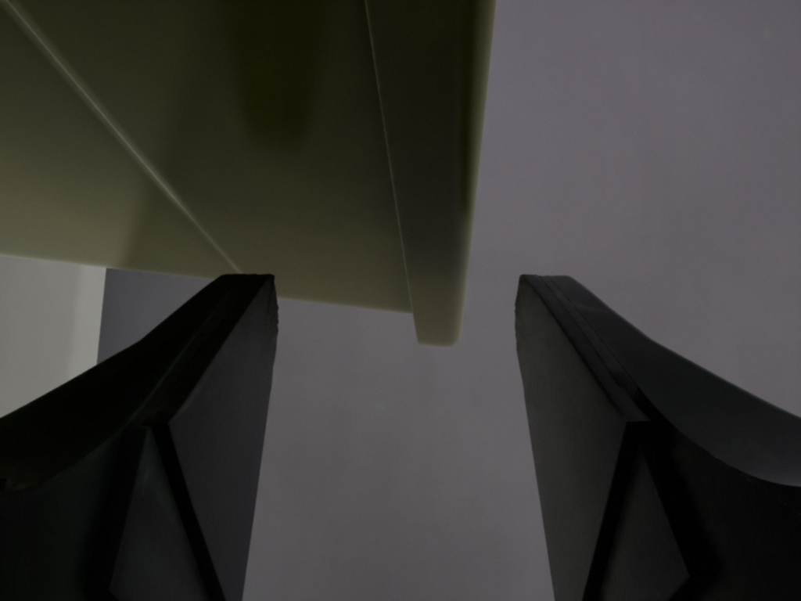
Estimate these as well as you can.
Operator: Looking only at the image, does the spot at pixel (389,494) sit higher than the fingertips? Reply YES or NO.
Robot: NO
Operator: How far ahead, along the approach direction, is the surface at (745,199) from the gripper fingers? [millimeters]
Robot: 193
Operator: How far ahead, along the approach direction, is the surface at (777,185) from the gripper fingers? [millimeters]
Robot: 199
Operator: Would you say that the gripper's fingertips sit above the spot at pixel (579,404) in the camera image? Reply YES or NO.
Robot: YES
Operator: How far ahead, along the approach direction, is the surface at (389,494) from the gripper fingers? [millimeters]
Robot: 66
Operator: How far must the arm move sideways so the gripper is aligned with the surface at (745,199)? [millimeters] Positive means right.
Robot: 170
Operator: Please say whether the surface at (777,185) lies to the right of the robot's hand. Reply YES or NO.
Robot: YES
